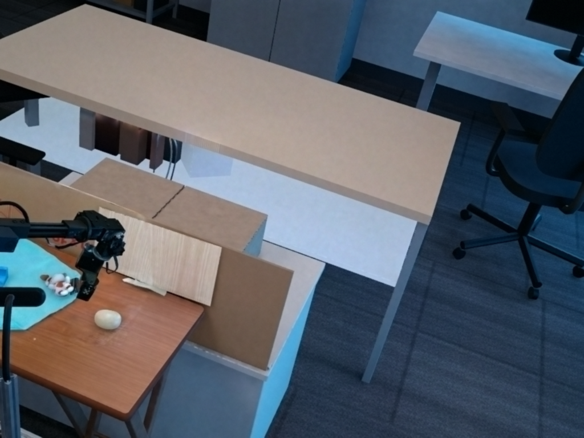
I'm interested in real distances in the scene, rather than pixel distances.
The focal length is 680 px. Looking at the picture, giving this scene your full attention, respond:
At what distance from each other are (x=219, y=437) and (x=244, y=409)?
0.149 m

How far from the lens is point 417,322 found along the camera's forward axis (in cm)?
271.1

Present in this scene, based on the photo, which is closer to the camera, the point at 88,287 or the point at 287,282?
the point at 88,287

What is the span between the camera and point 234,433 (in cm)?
174.2

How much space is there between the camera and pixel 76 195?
1.540m

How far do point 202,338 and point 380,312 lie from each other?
1267 mm

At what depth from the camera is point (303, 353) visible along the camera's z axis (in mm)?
2454

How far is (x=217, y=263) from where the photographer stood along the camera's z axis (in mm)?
1494

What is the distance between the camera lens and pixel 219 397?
5.549ft

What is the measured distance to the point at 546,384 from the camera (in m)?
2.561

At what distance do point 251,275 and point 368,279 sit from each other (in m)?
1.460

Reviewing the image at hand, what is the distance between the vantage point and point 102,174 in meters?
1.857

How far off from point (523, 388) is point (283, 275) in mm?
1468

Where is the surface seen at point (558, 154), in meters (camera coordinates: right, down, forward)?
(1.041, -0.253, 2.648)

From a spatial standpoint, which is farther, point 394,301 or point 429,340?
point 429,340

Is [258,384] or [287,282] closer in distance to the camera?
[287,282]

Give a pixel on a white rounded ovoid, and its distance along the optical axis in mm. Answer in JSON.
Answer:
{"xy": [109, 321], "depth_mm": 1414}

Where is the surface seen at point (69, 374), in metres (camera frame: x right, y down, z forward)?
(-0.433, 0.303, 1.320)
